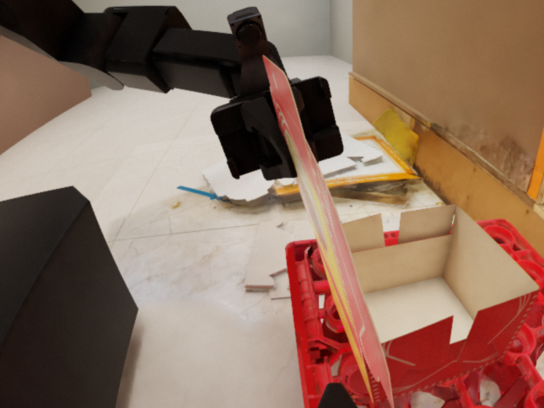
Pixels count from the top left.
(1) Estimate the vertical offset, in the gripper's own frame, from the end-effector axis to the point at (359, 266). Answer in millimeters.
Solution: Down by 24mm
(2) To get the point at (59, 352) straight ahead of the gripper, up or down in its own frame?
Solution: Down
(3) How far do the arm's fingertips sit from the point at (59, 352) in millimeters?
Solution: 326mm
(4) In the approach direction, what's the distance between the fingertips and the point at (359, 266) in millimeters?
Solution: 168mm
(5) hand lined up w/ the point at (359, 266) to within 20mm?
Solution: No
